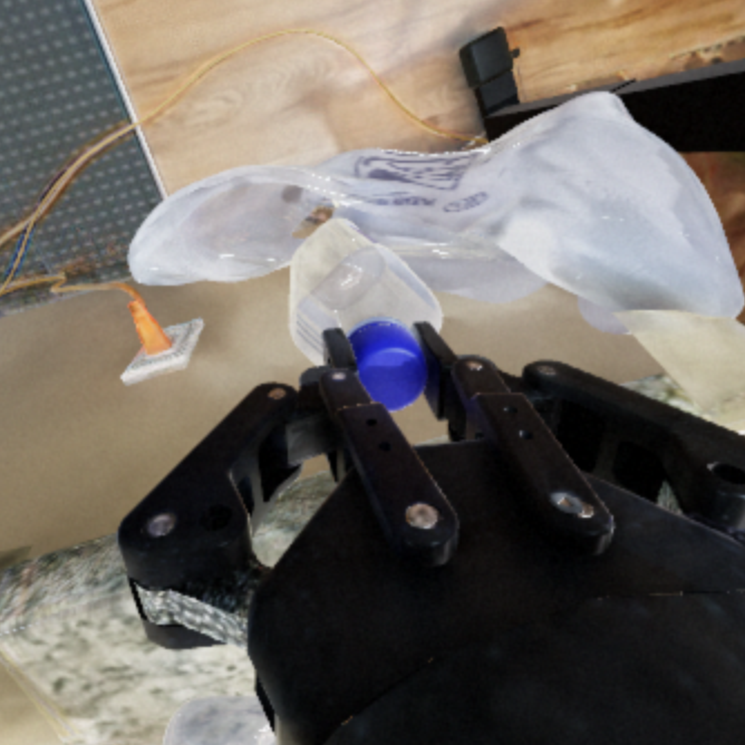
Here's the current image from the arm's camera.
tool-frame move to the plastic bag at 596,197: right: 6 in, up: 2 in, forward: 3 in
the empty water bottle at 324,291 left/right of gripper: left
the empty water bottle at 324,291 distance to camera: 7 in
